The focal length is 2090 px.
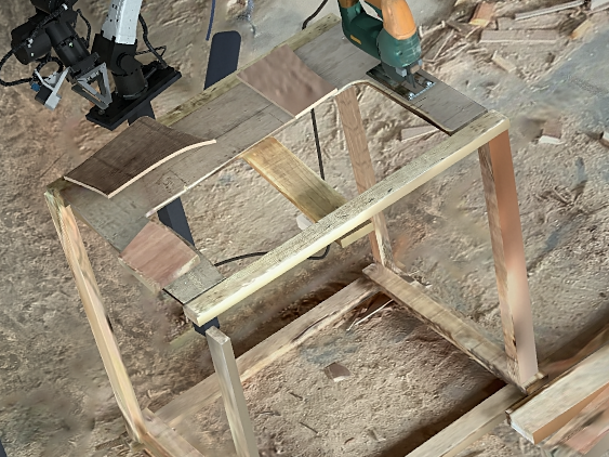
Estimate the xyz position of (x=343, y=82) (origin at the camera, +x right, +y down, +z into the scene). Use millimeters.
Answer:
(78, -293, 4213)

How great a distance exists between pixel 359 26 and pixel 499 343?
82.4cm

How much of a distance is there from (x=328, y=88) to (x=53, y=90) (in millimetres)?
549

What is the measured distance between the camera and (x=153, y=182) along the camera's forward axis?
4.092 meters

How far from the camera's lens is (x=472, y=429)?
440.7 centimetres

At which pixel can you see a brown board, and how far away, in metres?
[136, 151], 4.161 metres

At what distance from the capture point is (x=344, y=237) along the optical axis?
390.1cm

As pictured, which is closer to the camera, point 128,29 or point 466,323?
point 128,29

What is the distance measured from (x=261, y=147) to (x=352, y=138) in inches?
16.84

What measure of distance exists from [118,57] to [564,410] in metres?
1.181

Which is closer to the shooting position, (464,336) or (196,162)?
(196,162)

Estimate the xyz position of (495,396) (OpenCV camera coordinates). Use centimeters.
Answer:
(40.9, 35.9, 446.4)

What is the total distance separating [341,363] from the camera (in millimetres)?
4653

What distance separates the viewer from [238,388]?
3.834 m

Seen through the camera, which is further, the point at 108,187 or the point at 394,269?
the point at 394,269

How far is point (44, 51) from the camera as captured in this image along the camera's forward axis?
4.166 m

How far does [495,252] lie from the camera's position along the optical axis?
424.0cm

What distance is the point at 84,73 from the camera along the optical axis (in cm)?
415.7
